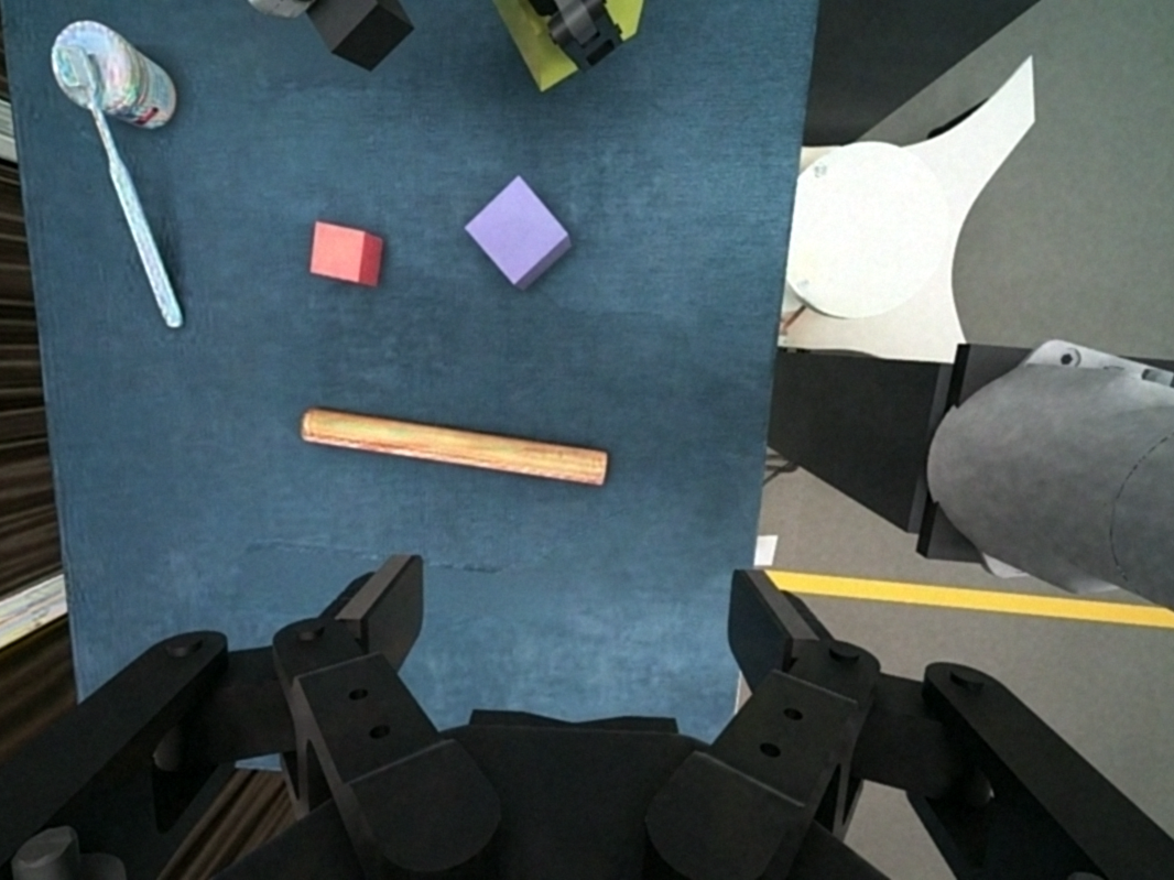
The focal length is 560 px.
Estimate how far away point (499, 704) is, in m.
0.495
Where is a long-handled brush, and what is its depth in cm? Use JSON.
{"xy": [75, 76], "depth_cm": 35.0}
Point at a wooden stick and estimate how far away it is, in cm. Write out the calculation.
Location: (523, 456)
Opposite edges: (300, 423), (605, 468)
Apparent size = √((605 - 300)² + (468 - 423)²) = 308 px
Physical size ≈ 23.7 cm
Distance = focal length · physical size / apparent size = 560 · 23.7 / 308 = 43.1 cm
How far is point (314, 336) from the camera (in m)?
0.442
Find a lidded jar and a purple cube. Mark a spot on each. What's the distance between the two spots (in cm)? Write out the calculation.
Lidded jar: pixel (161, 102), depth ≈ 40.0 cm
Purple cube: pixel (509, 223), depth ≈ 37.4 cm
Gap across the image ≈ 27.2 cm
Depth gap = 40.0 - 37.4 = 2.6 cm
Straight-line distance = √(gap across the image² + depth gap²) = √(27.2² + 2.6²) = 27.3 cm
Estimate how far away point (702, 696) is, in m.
0.487
